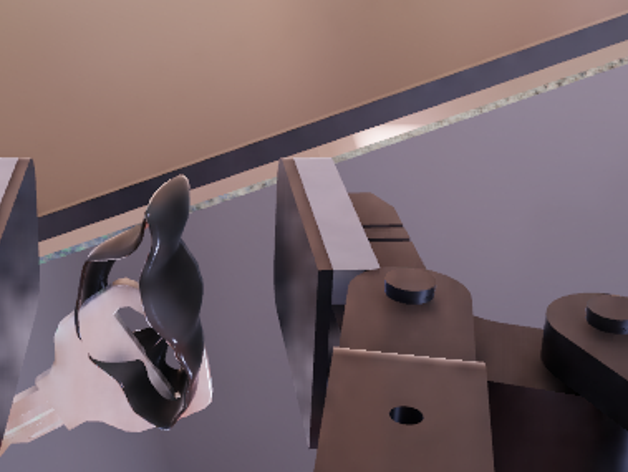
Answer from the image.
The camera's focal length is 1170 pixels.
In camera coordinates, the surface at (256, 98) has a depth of 25 cm.
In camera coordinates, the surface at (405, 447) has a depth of 8 cm.
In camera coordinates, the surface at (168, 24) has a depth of 35 cm.
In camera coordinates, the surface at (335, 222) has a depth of 13 cm.
